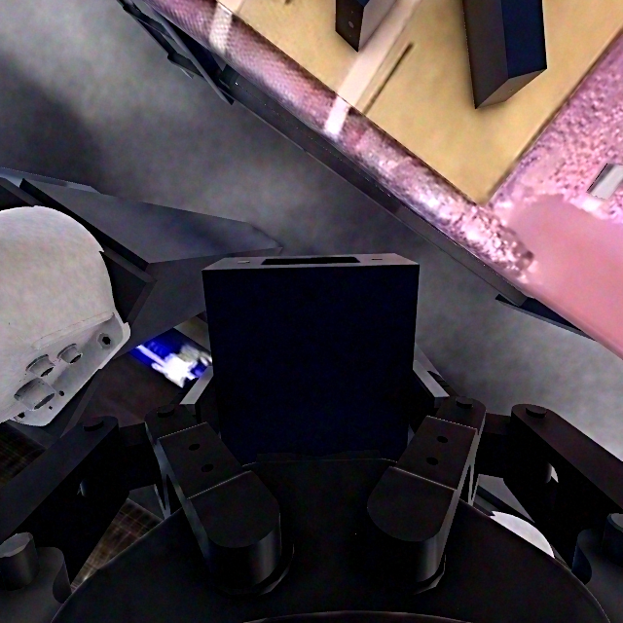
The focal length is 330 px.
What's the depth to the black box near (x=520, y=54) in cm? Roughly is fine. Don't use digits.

Thirty centimetres.

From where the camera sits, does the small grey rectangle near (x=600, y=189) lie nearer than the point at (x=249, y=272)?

No.

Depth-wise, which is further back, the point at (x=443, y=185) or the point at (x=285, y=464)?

The point at (x=443, y=185).

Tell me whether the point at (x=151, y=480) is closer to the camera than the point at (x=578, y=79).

Yes.

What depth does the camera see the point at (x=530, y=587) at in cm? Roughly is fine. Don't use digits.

Five centimetres.

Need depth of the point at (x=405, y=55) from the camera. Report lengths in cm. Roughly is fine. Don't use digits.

Thirty-eight centimetres.

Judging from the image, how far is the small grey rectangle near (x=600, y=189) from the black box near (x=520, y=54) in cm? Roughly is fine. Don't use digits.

Twenty centimetres.

